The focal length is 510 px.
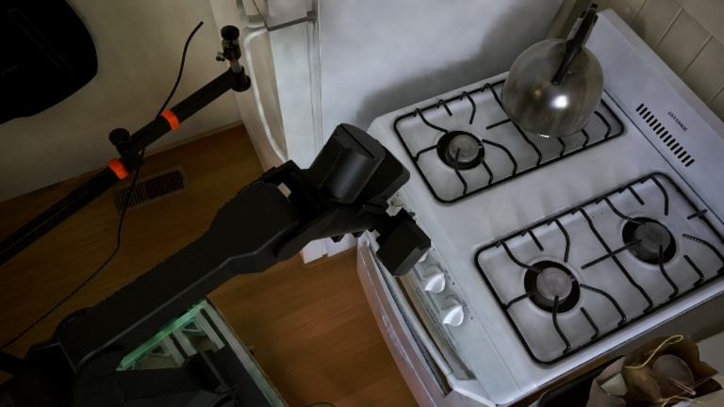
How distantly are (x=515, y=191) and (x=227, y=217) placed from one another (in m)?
0.685

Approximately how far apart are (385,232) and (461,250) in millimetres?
371

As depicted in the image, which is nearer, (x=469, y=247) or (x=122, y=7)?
(x=469, y=247)

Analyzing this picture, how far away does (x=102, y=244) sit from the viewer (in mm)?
1956

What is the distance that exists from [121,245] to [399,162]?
1692 mm

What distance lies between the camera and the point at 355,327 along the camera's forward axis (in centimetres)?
180.8

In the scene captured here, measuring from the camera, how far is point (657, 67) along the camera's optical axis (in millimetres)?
1045

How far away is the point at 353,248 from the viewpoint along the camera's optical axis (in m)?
1.955

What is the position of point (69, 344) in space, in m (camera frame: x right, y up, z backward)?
(-0.240, -0.115, -0.420)

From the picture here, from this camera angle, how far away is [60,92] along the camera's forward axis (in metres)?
1.660

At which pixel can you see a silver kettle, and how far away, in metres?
[524,90], 0.994 metres

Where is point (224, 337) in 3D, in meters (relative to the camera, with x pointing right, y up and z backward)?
(-0.274, -0.268, -1.024)

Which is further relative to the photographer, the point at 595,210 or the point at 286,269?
the point at 286,269

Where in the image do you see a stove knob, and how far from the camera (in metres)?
[430, 281], 0.960 metres

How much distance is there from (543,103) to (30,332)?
1.827 metres

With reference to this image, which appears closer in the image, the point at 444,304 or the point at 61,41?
the point at 444,304

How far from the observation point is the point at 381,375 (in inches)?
68.12

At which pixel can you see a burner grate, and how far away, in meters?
[579, 208], 0.967 meters

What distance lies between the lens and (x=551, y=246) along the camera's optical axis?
0.982m

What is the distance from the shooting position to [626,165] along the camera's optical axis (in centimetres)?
104.9
